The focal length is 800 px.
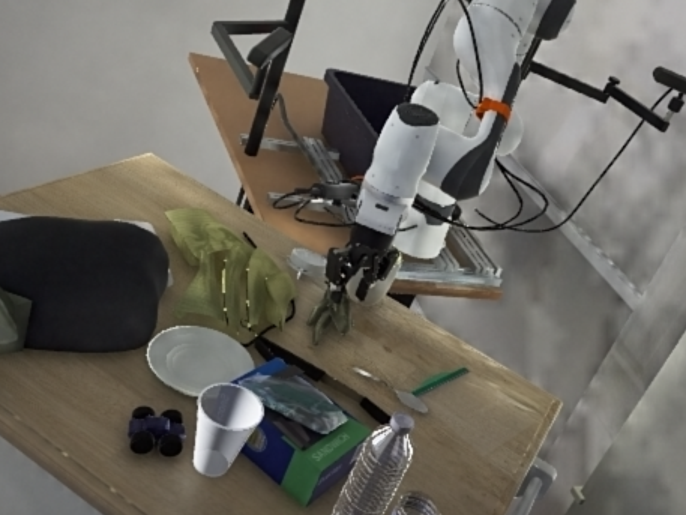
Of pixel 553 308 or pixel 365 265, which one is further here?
pixel 553 308

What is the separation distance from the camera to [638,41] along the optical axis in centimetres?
223.2

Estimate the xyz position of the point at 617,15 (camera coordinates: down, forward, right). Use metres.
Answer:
(-0.715, 2.328, 0.812)

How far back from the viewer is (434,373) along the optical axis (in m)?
1.48

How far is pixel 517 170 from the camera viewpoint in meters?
2.69

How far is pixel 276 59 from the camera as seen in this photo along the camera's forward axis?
79.36 inches

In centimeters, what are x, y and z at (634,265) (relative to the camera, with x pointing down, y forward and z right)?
(2.0, 214.2, 78.9)

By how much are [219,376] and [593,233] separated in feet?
4.62

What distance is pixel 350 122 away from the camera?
7.299 feet

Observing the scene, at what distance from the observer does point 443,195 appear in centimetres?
179.8

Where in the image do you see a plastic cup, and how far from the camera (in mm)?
(236,410), 1120 mm

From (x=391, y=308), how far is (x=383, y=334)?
0.321 ft

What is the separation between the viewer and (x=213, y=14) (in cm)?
305.4

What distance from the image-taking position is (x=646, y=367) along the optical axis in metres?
2.03

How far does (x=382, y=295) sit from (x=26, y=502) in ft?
2.35

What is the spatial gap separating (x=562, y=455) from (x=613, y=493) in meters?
0.96

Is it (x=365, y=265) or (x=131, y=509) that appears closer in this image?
(x=131, y=509)

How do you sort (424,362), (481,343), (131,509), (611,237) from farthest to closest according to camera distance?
1. (481,343)
2. (611,237)
3. (424,362)
4. (131,509)
